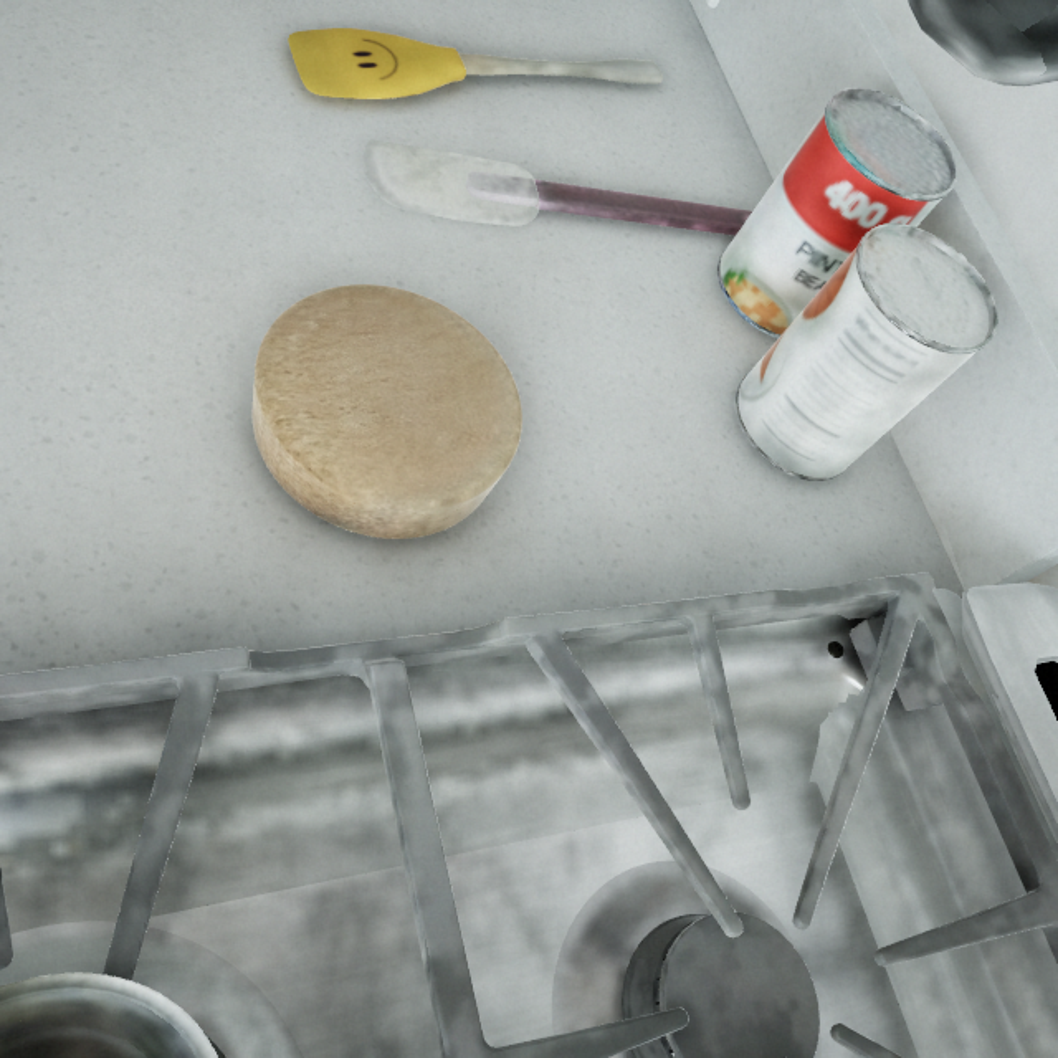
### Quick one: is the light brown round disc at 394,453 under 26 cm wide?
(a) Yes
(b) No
(a) Yes

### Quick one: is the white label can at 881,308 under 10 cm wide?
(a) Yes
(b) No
(a) Yes

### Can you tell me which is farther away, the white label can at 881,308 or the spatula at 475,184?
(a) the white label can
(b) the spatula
(b) the spatula

